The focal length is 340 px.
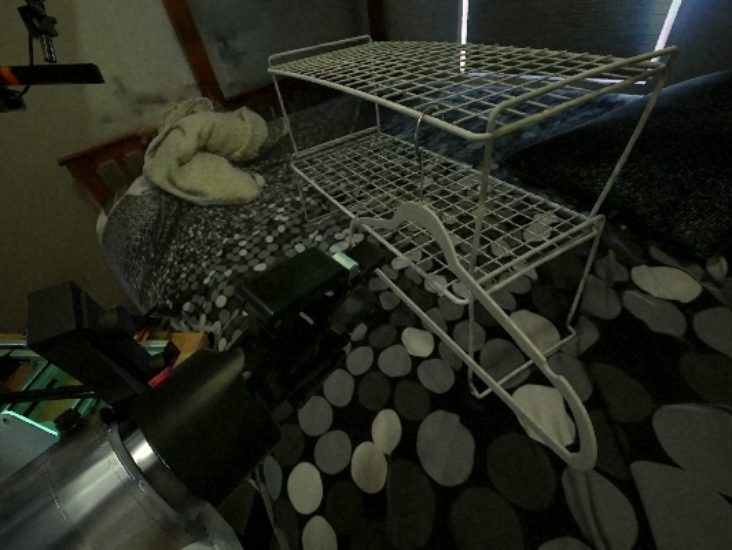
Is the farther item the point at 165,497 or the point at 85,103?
the point at 85,103

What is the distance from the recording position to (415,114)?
318mm

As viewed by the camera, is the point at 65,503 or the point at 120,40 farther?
the point at 120,40

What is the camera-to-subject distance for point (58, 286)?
175 mm

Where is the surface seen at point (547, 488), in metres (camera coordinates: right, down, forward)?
(0.197, 0.234, 0.380)

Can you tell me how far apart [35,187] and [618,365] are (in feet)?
5.912

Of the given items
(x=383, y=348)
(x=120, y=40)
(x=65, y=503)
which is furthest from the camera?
(x=120, y=40)

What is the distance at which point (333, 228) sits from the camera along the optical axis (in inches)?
32.37

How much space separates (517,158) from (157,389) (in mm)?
897

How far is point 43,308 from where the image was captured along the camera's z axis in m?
0.166

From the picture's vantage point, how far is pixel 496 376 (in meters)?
0.512

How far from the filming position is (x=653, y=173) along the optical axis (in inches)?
24.91

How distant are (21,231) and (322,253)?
166.7cm

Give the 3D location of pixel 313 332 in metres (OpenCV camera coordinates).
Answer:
(-0.032, 0.034, 0.201)

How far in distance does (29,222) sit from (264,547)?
142.4 cm

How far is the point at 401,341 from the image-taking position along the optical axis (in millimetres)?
529

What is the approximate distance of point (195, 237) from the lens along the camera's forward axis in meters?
0.870
